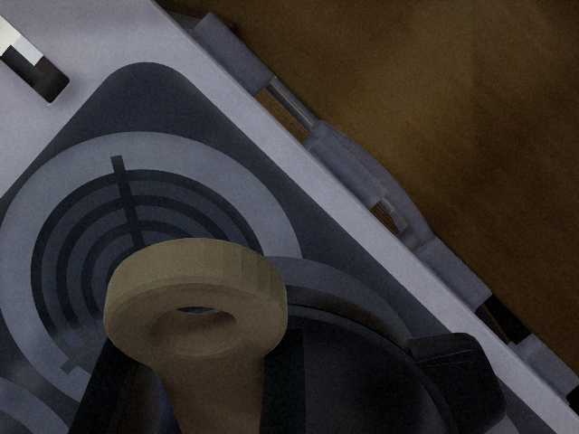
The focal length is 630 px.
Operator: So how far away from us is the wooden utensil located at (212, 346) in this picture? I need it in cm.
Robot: 10.3
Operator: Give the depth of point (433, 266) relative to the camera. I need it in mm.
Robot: 291
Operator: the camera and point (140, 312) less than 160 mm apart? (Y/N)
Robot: Y.
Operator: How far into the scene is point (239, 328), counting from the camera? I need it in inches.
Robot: 3.9
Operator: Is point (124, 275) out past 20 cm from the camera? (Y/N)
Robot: N.
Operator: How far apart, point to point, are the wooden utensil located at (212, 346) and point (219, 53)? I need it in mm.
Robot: 189
